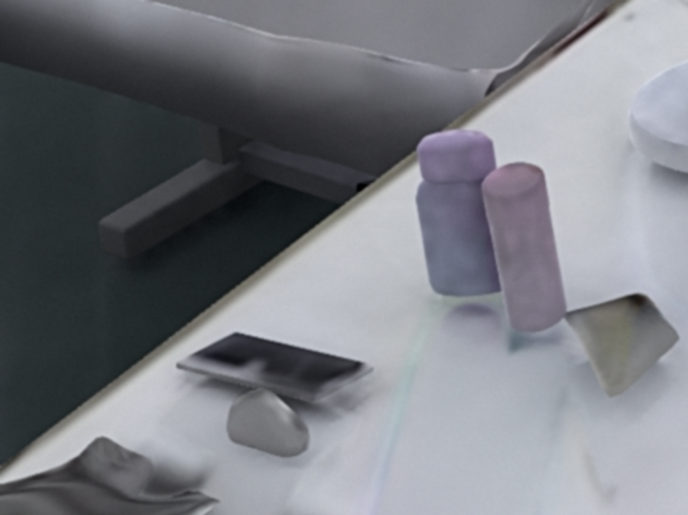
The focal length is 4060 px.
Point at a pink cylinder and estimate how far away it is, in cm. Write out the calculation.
Location: (528, 312)
Opposite edges: (509, 163), (541, 331)
Span in pixels = sqrt((541 - 509)**2 + (331 - 163)**2) = 171 px
Physical span ~ 15.7 cm
Distance from the camera = focal length * physical span / span in pixels = 4060 * 15.7 / 171 = 372.8 cm
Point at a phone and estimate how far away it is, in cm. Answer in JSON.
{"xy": [276, 370], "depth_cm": 362.0}
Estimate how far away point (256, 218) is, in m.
5.298
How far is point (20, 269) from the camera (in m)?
5.239
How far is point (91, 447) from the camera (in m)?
3.560
